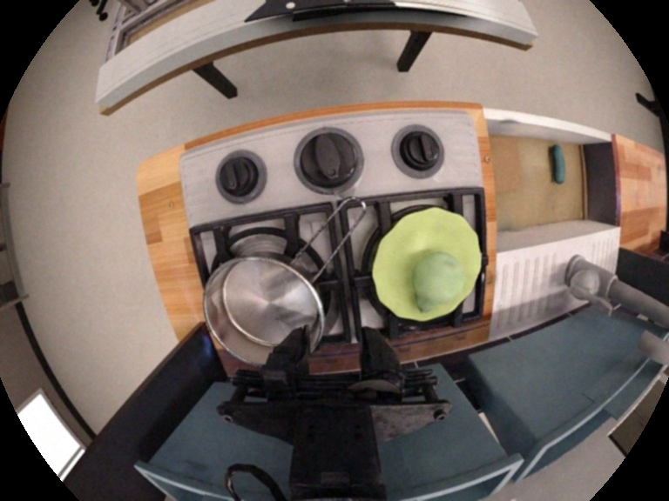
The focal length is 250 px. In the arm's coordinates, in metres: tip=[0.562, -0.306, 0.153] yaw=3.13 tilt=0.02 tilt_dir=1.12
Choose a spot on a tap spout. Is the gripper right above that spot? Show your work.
Tap spout: at (611, 290)
Going straight down, the gripper lands at: (335, 292)
Error right in the picture ≈ 0.325 m
Error up in the picture ≈ 0.006 m
Picture right, in the arm's axes = (cos(yaw), sin(yaw)) = (cos(3.13), sin(3.13)) = (-1.000, 0.012)
Picture up, in the arm's axes = (-sin(yaw), cos(yaw)) = (-0.012, -1.000)
Move = error right × picture right + error up × picture up = 0.325 × (-1.000, 0.012) + 0.006 × (-0.012, -1.000) = (-0.325, -0.002) m
Target = tip + move = (0.562, -0.306) + (-0.325, -0.002) = (0.237, -0.308) m
Distance to move = √((-0.325)² + (-0.002)²) = 0.325 m
Lined up (within 0.02 m)? 0.325 ≥ 0.02, so no
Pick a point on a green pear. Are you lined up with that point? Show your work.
Green pear: at (436, 275)
Going straight down, the gripper lands at: (335, 292)
Error right in the picture ≈ 0.070 m
Error up in the picture ≈ 0.036 m
Picture right, in the arm's axes = (cos(yaw), sin(yaw)) = (cos(3.13), sin(3.13)) = (-1.000, 0.012)
Picture up, in the arm's axes = (-sin(yaw), cos(yaw)) = (-0.012, -1.000)
Move = error right × picture right + error up × picture up = 0.070 × (-1.000, 0.012) + 0.036 × (-0.012, -1.000) = (-0.070, -0.035) m
Target = tip + move = (0.562, -0.306) + (-0.070, -0.035) = (0.492, -0.341) m
Distance to move = √((-0.070)² + (-0.035)²) = 0.078 m
Lined up (within 0.02 m)? 0.078 ≥ 0.02, so no
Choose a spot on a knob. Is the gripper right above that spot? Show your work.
Knob: at (337, 157)
Going straight down, the gripper lands at: (335, 292)
Error right in the picture ≈ 0.002 m
Error up in the picture ≈ 0.116 m
Picture right, in the arm's axes = (cos(yaw), sin(yaw)) = (cos(3.13), sin(3.13)) = (-1.000, 0.012)
Picture up, in the arm's axes = (-sin(yaw), cos(yaw)) = (-0.012, -1.000)
Move = error right × picture right + error up × picture up = 0.002 × (-1.000, 0.012) + 0.116 × (-0.012, -1.000) = (-0.003, -0.116) m
Target = tip + move = (0.562, -0.306) + (-0.003, -0.116) = (0.559, -0.422) m
Distance to move = √((-0.003)² + (-0.116)²) = 0.116 m
Lined up (within 0.02 m)? 0.116 ≥ 0.02, so no
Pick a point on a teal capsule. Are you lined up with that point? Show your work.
Teal capsule: at (558, 179)
Going straight down, the gripper lands at: (335, 292)
Error right in the picture ≈ 0.371 m
Error up in the picture ≈ 0.139 m
Picture right, in the arm's axes = (cos(yaw), sin(yaw)) = (cos(3.13), sin(3.13)) = (-1.000, 0.012)
Picture up, in the arm's axes = (-sin(yaw), cos(yaw)) = (-0.012, -1.000)
Move = error right × picture right + error up × picture up = 0.371 × (-1.000, 0.012) + 0.139 × (-0.012, -1.000) = (-0.373, -0.135) m
Target = tip + move = (0.562, -0.306) + (-0.373, -0.135) = (0.189, -0.441) m
Distance to move = √((-0.373)² + (-0.135)²) = 0.397 m
Lined up (within 0.02 m)? 0.397 ≥ 0.02, so no
